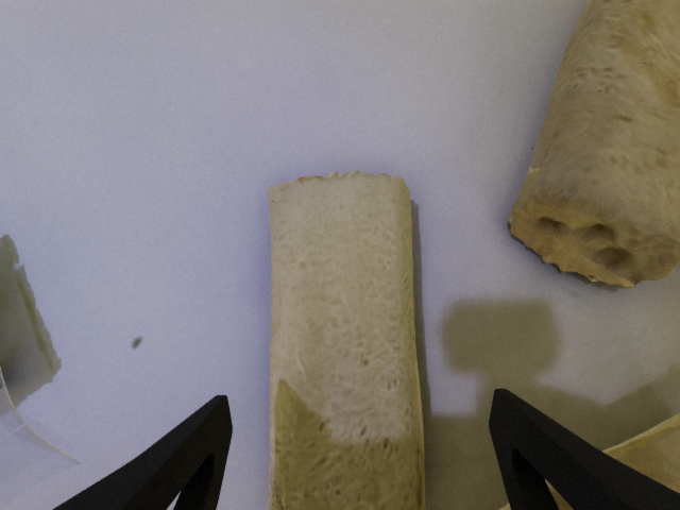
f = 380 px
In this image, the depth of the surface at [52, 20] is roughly 20 cm.
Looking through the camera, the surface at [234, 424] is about 18 cm away.
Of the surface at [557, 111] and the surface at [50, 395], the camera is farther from the surface at [50, 395].
